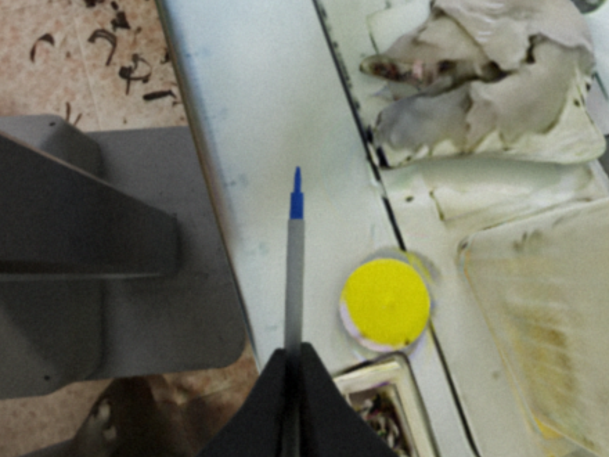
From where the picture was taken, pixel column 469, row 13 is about 9 inches away.
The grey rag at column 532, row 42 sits 9 inches from the camera.
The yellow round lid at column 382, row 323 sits 8 inches from the camera.
